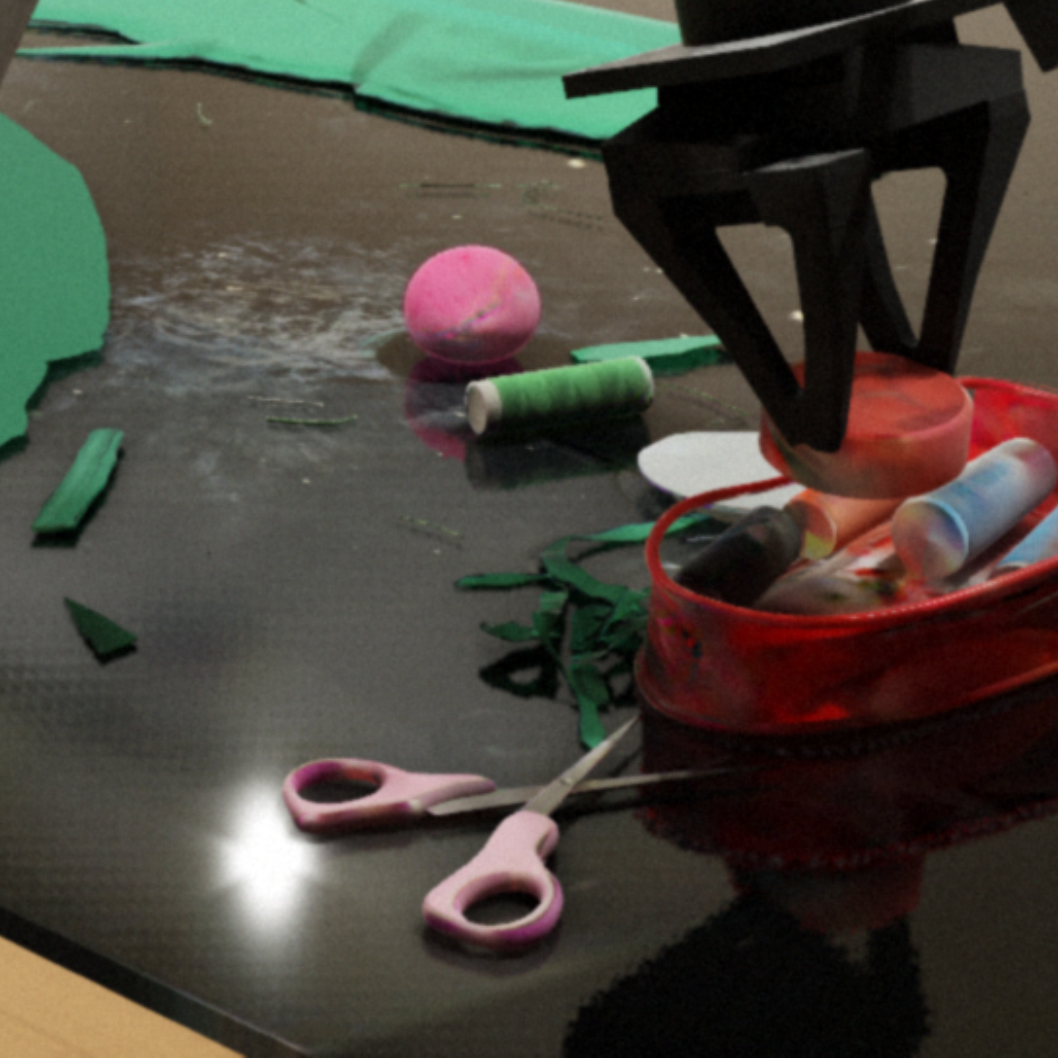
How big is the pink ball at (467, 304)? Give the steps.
Physical size ≈ 4.5 cm
Opposite edges: (401, 304), (542, 304)
Apparent size = 542 - 401 = 141 px
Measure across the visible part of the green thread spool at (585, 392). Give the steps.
Physical size ≈ 5.8 cm
Opposite edges: (466, 411), (653, 382)
Apparent size = √((653 - 466)² + (411 - 382)²) = 189 px
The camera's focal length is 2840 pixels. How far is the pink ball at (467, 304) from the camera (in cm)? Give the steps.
Depth = focal length × physical size / apparent size = 2840 × 4.5 / 141 = 90.6 cm
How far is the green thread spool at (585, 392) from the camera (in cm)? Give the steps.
Depth = focal length × physical size / apparent size = 2840 × 5.8 / 189 = 87.2 cm
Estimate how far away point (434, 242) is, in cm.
100.8
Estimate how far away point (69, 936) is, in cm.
60.9
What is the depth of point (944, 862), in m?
0.645
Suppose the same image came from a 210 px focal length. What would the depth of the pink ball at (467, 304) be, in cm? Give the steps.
Depth = focal length × physical size / apparent size = 210 × 4.5 / 141 = 6.7 cm
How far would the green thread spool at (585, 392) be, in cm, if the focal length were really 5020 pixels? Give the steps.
Depth = focal length × physical size / apparent size = 5020 × 5.8 / 189 = 154.1 cm
